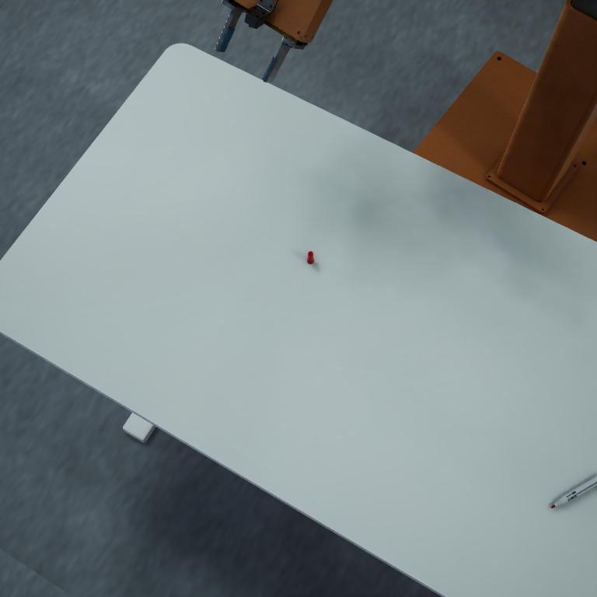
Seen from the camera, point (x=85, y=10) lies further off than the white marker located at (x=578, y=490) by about 4.4 feet.
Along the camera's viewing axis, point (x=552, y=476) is 4.6 feet out.
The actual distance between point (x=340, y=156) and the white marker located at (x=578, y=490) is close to 2.5 feet.
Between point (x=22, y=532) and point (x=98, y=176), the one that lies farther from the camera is point (x=22, y=532).
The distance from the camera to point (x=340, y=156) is 5.4 feet.
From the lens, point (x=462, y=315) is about 5.0 feet away.
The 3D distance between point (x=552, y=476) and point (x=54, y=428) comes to 4.4 feet.
